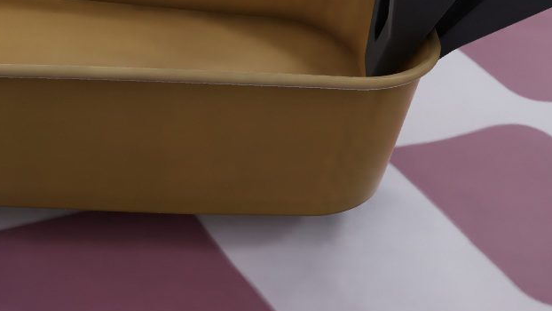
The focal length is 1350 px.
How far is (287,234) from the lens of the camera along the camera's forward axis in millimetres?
391

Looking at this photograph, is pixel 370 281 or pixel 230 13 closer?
pixel 370 281

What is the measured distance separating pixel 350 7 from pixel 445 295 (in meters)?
0.111

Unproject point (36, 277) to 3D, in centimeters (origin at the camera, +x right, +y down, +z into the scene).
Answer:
(-6.4, 3.2, 35.8)

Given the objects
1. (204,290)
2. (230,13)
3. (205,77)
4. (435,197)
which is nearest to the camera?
(205,77)

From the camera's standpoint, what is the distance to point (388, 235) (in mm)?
397

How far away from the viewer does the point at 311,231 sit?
1.291ft

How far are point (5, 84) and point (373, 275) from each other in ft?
0.383

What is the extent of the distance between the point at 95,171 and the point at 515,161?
152 millimetres

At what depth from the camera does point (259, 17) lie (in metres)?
0.454

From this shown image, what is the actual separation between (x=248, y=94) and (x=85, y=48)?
9.1 centimetres

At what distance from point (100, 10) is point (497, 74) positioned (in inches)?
5.78

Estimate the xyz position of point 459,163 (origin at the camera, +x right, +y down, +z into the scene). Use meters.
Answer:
(0.059, 0.002, 0.436)

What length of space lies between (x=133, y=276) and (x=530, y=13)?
0.128 meters

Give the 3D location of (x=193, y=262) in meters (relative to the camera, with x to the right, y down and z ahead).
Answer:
(-0.023, 0.030, 0.374)

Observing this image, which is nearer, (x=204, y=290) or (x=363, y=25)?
(x=204, y=290)

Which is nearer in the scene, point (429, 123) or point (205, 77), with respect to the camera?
point (205, 77)

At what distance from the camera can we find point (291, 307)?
365 mm

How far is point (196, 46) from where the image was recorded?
0.431m

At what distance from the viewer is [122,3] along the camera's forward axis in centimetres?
44.5

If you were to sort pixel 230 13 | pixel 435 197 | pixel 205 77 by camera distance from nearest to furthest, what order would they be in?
1. pixel 205 77
2. pixel 435 197
3. pixel 230 13

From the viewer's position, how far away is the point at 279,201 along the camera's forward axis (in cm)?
37.2

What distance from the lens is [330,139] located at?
0.360 metres
